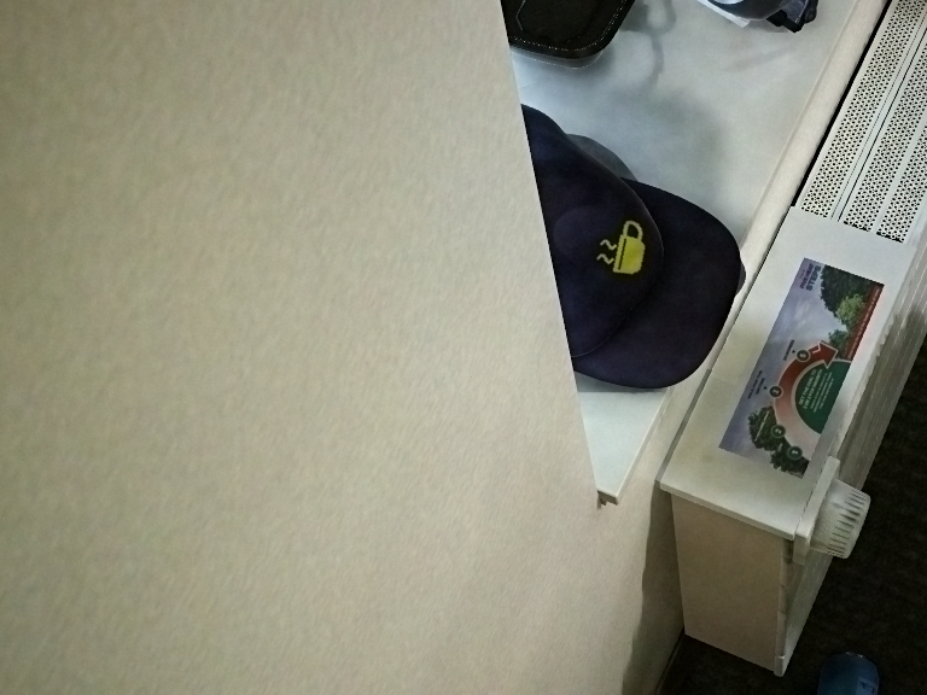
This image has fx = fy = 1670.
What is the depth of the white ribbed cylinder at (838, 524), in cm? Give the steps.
Actual size ~ 6.1 cm
Edges: (827, 553), (853, 487)
Size in pixels = sqrt((853 - 827)**2 + (553 - 487)**2) = 71 px
Depth = focal length * actual size / size in pixels = 1670 * 6.1 / 71 = 143.5 cm
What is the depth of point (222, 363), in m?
0.62
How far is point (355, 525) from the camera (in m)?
0.81
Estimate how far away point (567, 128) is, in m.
1.41
